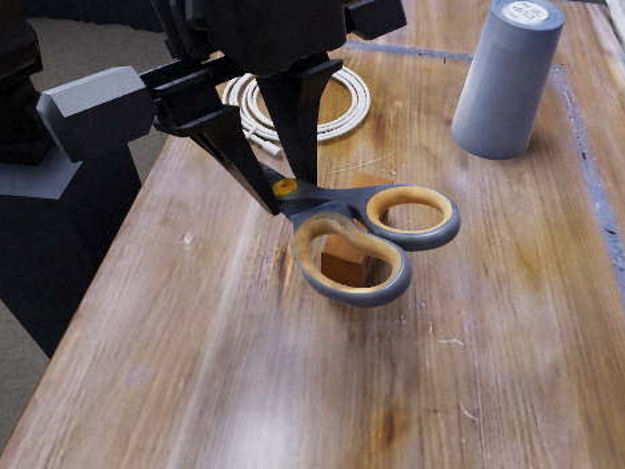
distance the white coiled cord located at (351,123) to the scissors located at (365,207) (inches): 13
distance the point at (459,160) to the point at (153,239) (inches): 13
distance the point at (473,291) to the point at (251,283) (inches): 8
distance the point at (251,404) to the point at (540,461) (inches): 8
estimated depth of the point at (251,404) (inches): 15
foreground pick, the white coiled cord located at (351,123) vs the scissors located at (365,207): scissors
